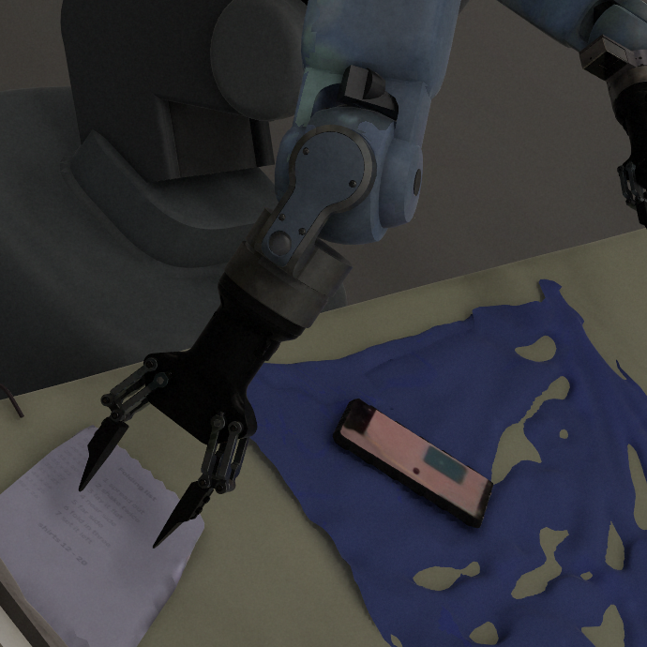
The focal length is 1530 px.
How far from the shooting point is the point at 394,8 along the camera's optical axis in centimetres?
105.5

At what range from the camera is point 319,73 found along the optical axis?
1077 mm

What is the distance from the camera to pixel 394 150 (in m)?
1.046

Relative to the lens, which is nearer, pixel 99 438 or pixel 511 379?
pixel 99 438

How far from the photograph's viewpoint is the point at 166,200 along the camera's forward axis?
1.886 m

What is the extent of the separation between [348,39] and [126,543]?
1.390 feet

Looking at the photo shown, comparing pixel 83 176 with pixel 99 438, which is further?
pixel 83 176

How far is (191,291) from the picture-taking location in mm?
1905

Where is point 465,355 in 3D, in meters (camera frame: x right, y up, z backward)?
(0.154, -0.035, -1.652)

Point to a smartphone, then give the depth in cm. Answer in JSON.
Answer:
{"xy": [440, 488], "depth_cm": 143.3}

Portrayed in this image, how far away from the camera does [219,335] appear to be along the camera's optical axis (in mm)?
1077

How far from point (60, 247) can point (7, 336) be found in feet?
0.407

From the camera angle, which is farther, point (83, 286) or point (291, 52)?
point (83, 286)

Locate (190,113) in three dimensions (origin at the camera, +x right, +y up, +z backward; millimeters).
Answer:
(-165, 260, -1918)

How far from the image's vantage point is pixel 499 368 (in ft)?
5.494

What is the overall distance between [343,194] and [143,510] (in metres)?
0.352

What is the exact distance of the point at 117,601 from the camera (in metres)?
1.138

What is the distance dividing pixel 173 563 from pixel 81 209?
81.2 centimetres
